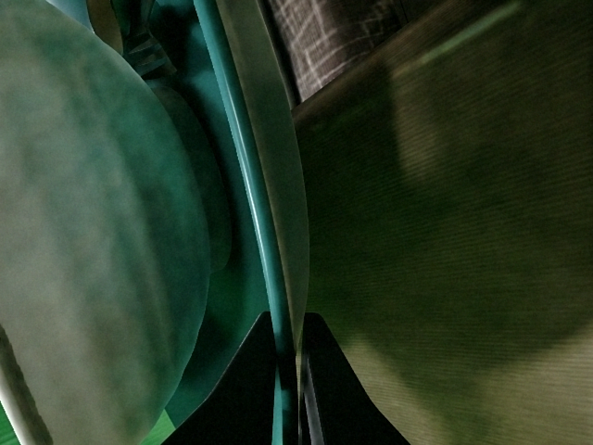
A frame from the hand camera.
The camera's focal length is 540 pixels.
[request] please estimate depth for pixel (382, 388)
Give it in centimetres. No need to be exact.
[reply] It's 23 centimetres away.
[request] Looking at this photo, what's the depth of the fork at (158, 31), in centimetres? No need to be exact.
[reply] Roughly 15 centimetres from the viewpoint.
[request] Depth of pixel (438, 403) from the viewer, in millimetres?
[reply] 198 millimetres.
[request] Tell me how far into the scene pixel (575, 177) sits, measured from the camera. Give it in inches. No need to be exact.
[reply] Estimated at 5 inches.
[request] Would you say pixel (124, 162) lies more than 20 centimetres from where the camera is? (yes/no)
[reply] No
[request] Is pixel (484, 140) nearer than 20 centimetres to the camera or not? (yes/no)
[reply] Yes
